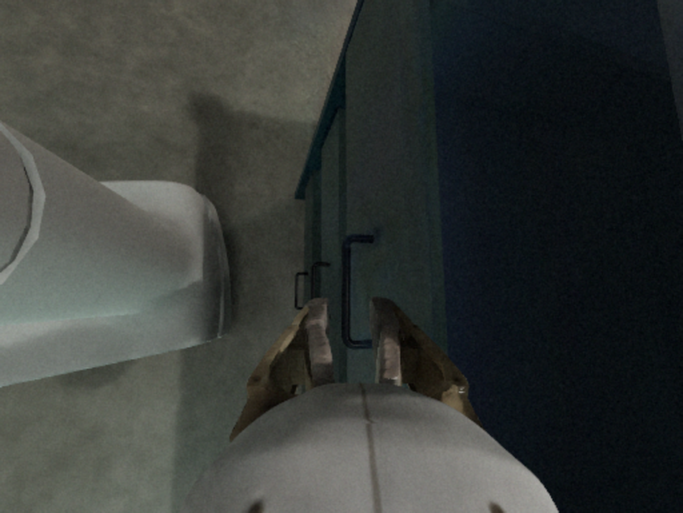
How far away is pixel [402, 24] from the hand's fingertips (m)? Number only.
0.218

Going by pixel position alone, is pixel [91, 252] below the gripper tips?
no

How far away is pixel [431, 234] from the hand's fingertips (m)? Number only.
0.082

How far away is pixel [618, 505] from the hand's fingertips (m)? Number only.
0.428

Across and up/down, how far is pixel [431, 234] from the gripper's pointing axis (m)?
0.062 to the right; 0.044 up

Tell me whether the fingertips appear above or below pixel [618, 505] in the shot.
above

